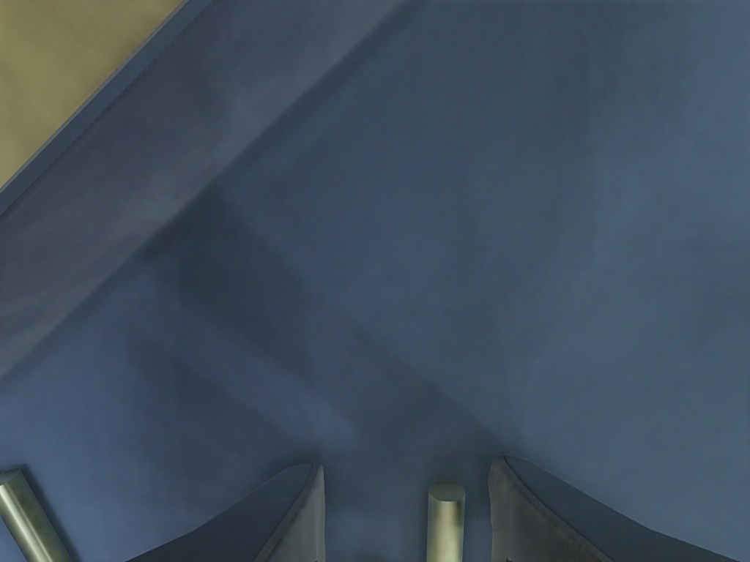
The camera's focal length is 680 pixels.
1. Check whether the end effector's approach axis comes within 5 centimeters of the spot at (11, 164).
Nope.
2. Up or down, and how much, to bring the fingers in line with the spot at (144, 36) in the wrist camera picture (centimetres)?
6.3 centimeters up.
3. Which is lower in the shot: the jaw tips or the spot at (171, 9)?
The jaw tips.
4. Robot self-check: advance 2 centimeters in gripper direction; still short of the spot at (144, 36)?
Nope.
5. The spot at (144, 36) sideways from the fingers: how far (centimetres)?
3.4 centimeters left.
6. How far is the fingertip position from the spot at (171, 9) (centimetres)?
7.3 centimeters.
